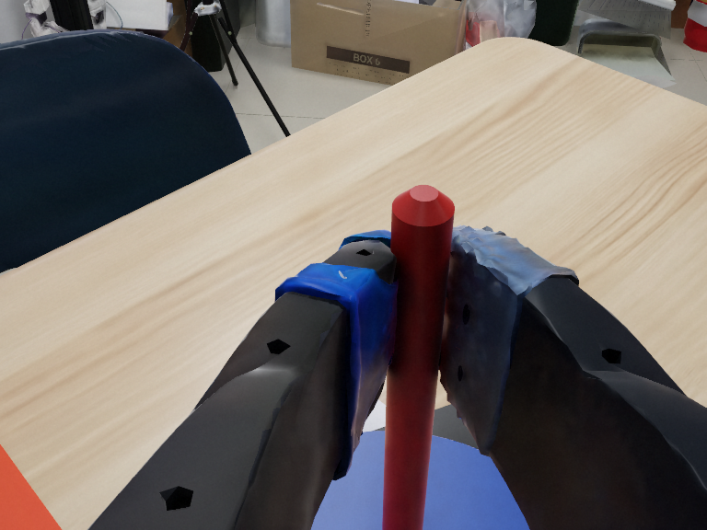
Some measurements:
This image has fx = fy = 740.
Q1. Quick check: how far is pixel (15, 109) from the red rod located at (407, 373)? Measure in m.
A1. 0.450

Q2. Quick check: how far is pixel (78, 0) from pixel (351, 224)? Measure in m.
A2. 1.482

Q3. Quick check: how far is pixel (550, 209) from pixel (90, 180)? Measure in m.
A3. 0.310

